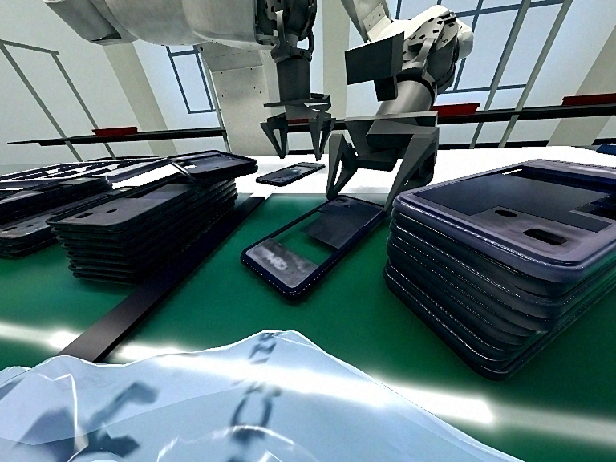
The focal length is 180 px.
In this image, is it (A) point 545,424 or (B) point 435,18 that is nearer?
(A) point 545,424

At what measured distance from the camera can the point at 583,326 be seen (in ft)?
0.341

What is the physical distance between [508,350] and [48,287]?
315mm

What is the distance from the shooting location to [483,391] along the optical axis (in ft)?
0.273

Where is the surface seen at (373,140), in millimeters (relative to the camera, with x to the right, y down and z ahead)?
(76, -105, 214)

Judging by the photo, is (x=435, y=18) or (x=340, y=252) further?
(x=435, y=18)

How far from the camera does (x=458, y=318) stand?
0.093 metres

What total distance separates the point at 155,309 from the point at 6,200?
0.338 meters

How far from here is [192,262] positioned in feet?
0.516

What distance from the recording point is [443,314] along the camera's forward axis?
0.098 m

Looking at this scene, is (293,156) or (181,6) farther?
(293,156)

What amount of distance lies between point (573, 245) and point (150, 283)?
0.741ft

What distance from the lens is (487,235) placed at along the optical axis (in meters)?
0.070

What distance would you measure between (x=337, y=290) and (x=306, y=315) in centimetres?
2.9

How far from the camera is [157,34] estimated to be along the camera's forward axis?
1.087ft

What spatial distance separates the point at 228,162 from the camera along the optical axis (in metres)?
0.236

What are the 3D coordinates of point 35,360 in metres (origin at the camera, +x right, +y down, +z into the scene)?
(-0.157, 0.074, 0.106)
